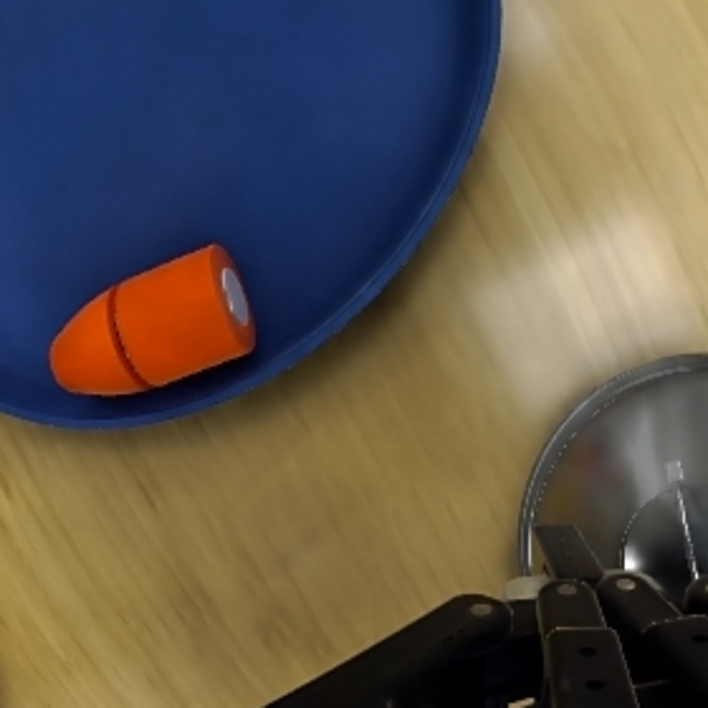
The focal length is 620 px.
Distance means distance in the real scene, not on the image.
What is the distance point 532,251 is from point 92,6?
177mm

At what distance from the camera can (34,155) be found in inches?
7.61

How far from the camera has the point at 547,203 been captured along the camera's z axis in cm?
18.4

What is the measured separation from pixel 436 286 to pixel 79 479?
0.461 feet

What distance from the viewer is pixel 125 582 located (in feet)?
0.685

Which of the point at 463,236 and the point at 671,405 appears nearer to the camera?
the point at 671,405

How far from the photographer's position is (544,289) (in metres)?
0.186

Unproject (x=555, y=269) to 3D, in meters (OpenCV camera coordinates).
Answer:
(0.062, -0.027, 0.185)

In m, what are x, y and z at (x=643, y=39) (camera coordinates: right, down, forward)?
(0.092, -0.109, 0.175)

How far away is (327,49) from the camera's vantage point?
0.597ft

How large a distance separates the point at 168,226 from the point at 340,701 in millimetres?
154

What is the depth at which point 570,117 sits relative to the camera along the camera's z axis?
0.180m

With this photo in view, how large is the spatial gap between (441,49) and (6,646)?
0.281 m

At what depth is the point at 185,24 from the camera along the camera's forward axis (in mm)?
185

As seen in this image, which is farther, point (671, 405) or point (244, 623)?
point (244, 623)

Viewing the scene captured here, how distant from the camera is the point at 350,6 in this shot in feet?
0.590

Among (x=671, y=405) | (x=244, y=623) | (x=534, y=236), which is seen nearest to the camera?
(x=671, y=405)

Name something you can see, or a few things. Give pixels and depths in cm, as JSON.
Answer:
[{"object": "blue plate", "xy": [289, 127], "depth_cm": 18.5}, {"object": "orange carrot", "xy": [183, 294], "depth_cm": 16.0}]
